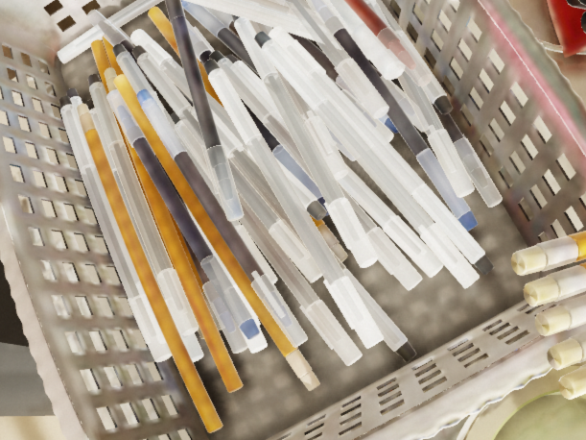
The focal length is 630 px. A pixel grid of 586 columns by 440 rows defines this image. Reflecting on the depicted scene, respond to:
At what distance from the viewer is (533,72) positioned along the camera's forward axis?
21.2cm

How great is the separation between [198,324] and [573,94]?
0.598 ft

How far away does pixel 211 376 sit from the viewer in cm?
27.8

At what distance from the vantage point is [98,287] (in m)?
0.27

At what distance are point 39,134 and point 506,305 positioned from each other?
0.23 meters

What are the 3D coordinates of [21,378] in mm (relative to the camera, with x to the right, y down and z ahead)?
(-232, 125, 492)

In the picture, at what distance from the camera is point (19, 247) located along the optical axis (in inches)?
9.53

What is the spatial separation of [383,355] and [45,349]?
0.14m

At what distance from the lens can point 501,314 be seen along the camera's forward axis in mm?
254

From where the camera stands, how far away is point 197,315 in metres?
0.27

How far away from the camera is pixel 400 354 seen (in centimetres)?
25.6

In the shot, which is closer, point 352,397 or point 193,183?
point 352,397

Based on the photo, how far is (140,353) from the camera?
0.27 meters

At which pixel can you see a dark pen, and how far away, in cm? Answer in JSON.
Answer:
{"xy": [177, 209], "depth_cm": 28.2}

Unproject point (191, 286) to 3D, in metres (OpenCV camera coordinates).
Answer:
(-0.045, 0.029, 0.277)

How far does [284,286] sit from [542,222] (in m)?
0.12
